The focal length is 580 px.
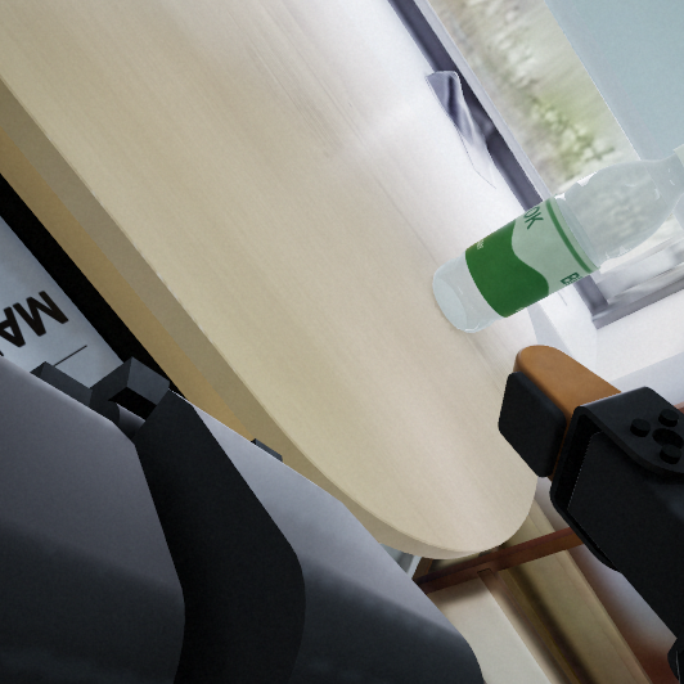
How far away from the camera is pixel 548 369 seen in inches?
6.01

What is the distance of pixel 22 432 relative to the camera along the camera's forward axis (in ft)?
0.110

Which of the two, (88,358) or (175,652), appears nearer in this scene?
(175,652)

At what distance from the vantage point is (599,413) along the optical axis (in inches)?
5.15

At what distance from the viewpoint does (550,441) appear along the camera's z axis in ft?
0.471

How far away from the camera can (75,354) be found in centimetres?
31.0

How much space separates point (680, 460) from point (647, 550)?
21 mm

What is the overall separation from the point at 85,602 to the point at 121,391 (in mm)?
35

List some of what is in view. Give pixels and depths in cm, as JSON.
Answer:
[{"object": "clear water bottle", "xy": [554, 235], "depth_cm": 39.3}, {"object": "grey cloth", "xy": [446, 88], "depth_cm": 108.2}]

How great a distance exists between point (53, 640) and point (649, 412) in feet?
0.440

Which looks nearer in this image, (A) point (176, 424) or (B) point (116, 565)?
(B) point (116, 565)

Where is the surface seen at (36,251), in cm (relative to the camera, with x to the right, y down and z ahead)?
(-16.5, -4.9, 31.6)

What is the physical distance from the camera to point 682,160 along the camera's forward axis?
362 millimetres

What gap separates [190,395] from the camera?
1.210ft

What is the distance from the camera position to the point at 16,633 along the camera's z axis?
0.96 inches

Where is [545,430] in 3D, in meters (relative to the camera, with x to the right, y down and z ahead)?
(0.051, 0.022, 0.144)

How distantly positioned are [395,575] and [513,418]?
0.114m

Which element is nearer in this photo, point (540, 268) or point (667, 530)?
point (667, 530)
